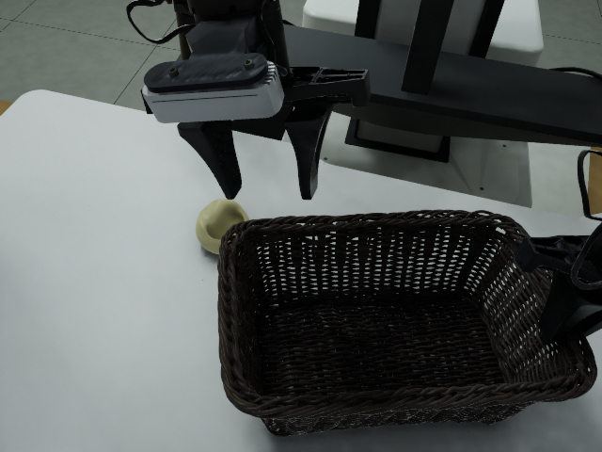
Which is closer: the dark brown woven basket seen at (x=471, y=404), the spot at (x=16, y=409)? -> Looking at the dark brown woven basket seen at (x=471, y=404) and the spot at (x=16, y=409), what sits nearer the lens is the dark brown woven basket seen at (x=471, y=404).
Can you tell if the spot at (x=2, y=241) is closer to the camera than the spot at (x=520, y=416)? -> Nope.
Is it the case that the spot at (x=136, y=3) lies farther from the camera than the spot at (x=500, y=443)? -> Nope.
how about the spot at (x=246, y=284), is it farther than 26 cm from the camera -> Yep.
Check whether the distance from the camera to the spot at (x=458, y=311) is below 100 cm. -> Yep.
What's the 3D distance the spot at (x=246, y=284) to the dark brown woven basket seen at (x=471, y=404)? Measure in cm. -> The direct distance between the spot at (x=246, y=284) and the dark brown woven basket seen at (x=471, y=404) works out to 22.5 cm.
